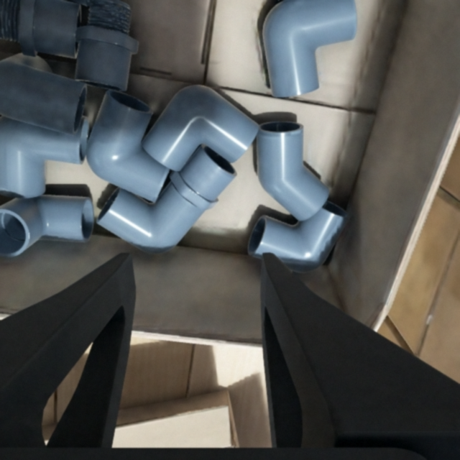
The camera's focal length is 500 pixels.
Query: How far must the fingertips go to be at the gray threaded adapter seen at (x=98, y=50)?
Result: 15.6 cm
Query: The gripper tips — how far from the gray elbow fitting seen at (x=177, y=129)?
Result: 14.2 cm
Query: Are the gripper fingertips closer than 9 cm to the gray angled elbow seen at (x=284, y=157)?
Result: no
Query: Would you say the gray elbow seen at (x=282, y=26) is less than 7 cm from the gripper's fingertips?
Result: no
Query: Approach-axis distance from fingertips to point (x=411, y=351), please.
Result: 13.0 cm
Query: How much approach distance remains between the fingertips and point (x=333, y=54)?
Result: 18.3 cm
Query: does the gripper need to shift left to line up with point (x=411, y=351)
Result: no
